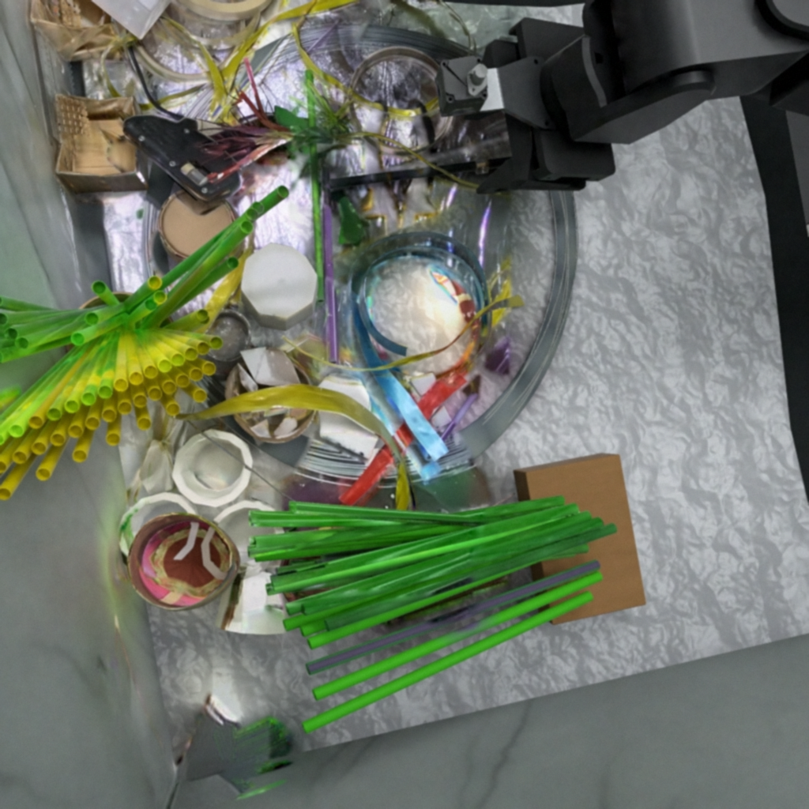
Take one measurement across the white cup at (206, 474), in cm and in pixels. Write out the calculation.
Physical size ≈ 5.3 cm
Edge pixels: (177, 453), (236, 497)
Size in pixels = √((236 − 177)² + (497 − 453)²) = 74 px
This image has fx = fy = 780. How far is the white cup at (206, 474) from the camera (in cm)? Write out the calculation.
Depth = focal length × physical size / size in pixels = 780 × 5.3 / 74 = 55.9 cm
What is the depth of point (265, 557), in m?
0.510
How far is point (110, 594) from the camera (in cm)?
50.3
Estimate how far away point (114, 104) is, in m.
0.569
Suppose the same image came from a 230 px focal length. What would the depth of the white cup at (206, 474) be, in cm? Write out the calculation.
Depth = focal length × physical size / size in pixels = 230 × 5.3 / 74 = 16.5 cm
